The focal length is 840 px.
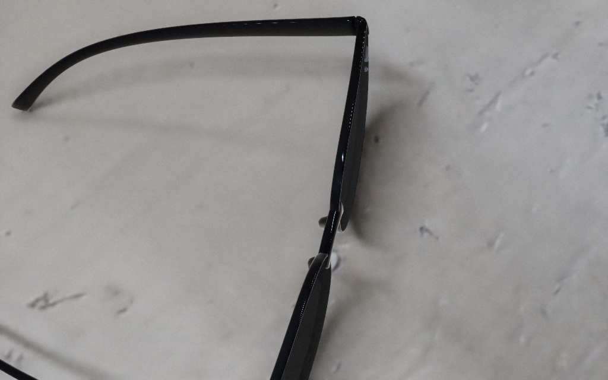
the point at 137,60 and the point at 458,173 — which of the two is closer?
the point at 458,173

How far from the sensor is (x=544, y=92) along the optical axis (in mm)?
316

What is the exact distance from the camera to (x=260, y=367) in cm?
28.7

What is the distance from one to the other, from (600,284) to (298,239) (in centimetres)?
10.5

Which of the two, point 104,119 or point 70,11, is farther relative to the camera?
point 70,11

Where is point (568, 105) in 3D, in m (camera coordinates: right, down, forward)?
(0.099, -0.031, 0.313)

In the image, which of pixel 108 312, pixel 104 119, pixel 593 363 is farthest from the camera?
pixel 104 119

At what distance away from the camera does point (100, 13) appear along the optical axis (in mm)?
356

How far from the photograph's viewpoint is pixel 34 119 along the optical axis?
33.8 centimetres

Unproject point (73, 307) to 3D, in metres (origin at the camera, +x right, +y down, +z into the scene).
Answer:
(-0.083, 0.042, 0.304)

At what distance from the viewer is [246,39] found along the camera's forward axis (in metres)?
0.342

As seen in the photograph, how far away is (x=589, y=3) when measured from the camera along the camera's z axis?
329mm

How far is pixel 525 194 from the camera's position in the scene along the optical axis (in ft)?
0.987

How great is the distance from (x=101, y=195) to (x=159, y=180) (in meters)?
0.023

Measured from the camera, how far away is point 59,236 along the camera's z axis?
316 millimetres

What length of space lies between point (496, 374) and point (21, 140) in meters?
0.202

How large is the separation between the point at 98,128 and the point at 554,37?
0.598 feet
